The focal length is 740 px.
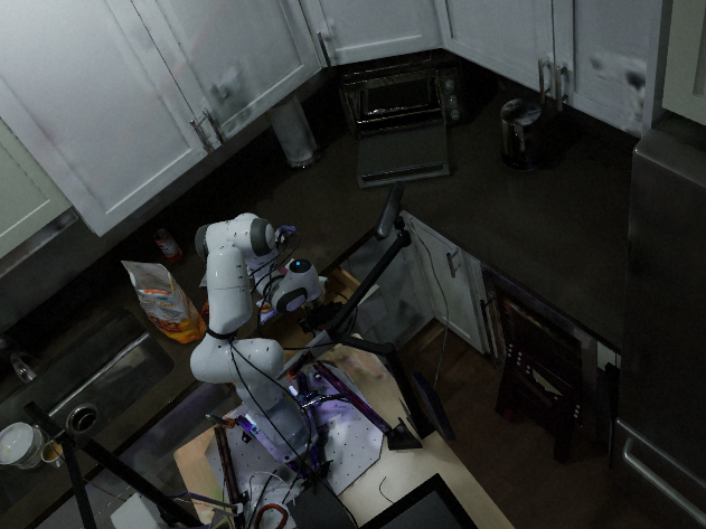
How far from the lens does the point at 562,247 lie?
2356mm

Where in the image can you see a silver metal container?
(525, 131)

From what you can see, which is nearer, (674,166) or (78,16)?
(674,166)

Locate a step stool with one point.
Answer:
(535, 379)

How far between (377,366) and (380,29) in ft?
3.50

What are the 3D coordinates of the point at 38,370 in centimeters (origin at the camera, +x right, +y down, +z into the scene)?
(-110.2, 37.3, 259.6)

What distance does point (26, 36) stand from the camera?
5.967ft

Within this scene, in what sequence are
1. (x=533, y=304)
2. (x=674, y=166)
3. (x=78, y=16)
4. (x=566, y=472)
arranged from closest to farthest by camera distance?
(x=674, y=166), (x=78, y=16), (x=533, y=304), (x=566, y=472)

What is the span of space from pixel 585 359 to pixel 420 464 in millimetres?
702

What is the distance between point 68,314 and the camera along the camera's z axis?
269.5 centimetres

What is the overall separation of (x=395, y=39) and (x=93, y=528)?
167.9 cm

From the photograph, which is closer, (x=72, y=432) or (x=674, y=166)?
(x=674, y=166)

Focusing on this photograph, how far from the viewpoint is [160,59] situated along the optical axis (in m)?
2.08

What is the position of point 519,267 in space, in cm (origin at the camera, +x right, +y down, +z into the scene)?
(52.9, 1.1, 235.0)

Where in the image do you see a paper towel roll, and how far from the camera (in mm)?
(291,117), 2685 mm

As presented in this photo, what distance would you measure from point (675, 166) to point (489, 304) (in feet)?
4.59

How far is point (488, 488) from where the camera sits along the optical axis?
2880 mm

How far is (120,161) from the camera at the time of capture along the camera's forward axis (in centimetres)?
217.4

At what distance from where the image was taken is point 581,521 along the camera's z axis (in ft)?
8.94

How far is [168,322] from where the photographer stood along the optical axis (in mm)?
2425
